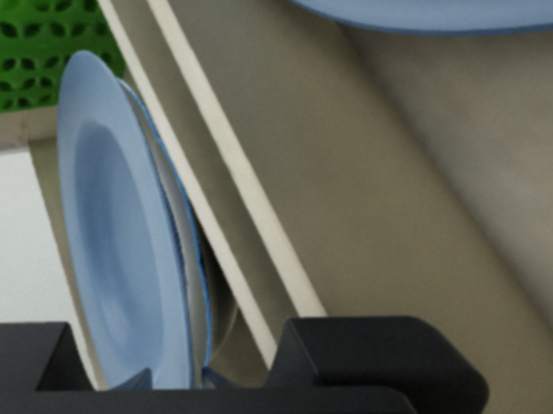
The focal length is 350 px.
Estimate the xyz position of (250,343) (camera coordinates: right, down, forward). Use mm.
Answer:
(-26, 91, 238)

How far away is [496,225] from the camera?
13.4 centimetres

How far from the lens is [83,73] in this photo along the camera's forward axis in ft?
0.59

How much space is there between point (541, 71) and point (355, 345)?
0.10 meters

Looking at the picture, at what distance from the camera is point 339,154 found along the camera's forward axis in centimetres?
11.4

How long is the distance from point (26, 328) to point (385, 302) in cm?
8.0

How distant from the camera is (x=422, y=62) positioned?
0.14m

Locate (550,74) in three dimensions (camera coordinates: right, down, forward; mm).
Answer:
(64, -35, 118)

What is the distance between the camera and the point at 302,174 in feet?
0.33

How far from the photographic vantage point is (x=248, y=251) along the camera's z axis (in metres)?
0.10

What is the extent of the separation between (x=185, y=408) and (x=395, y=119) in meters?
0.13

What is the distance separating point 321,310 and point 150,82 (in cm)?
9.2

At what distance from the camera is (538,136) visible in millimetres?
123

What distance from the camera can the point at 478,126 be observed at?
0.13 meters

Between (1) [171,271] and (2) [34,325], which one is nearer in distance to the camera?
(2) [34,325]

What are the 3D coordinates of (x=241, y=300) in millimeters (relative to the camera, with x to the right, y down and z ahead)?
(-14, 27, 103)

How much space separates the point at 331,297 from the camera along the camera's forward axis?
0.287 ft

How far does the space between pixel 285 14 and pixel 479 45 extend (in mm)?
60

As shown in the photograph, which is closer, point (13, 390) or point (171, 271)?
point (13, 390)

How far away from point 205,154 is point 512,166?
8.9cm
